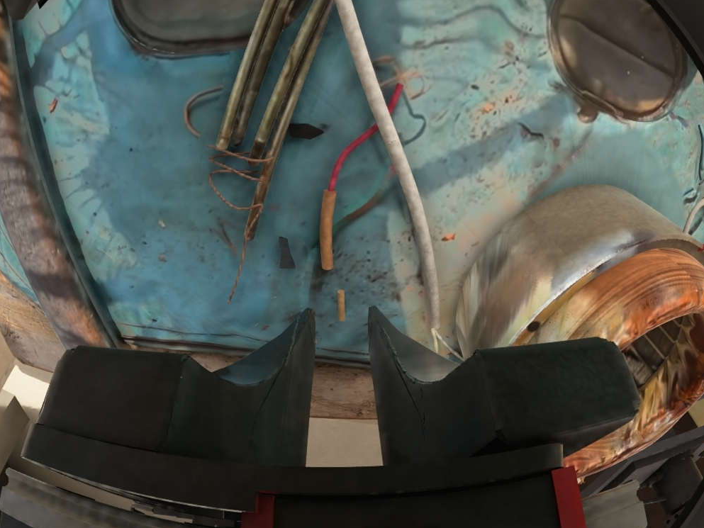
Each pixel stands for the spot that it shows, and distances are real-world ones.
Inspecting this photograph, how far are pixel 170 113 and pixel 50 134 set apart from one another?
0.209ft

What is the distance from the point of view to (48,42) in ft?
0.305

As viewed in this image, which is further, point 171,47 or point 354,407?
point 354,407

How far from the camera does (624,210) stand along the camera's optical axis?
0.351 feet

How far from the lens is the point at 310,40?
0.325ft

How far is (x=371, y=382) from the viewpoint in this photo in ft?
0.625

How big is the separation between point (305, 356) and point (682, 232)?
143mm

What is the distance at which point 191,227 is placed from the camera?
13.9 cm

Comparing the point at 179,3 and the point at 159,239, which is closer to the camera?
the point at 179,3

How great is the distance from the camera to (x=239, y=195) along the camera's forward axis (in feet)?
0.437

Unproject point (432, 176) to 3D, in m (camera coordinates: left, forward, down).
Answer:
(-0.030, 0.131, -0.033)

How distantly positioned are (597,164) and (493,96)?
2.25 inches

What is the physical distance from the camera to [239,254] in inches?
5.77

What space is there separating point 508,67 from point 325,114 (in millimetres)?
68

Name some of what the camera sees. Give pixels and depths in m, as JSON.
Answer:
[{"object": "black scrap", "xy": [308, 132], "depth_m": 0.119}]

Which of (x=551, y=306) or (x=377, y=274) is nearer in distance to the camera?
(x=551, y=306)

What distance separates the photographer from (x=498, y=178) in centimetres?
13.1

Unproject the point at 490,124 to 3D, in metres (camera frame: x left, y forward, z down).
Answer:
(-0.050, 0.120, -0.051)
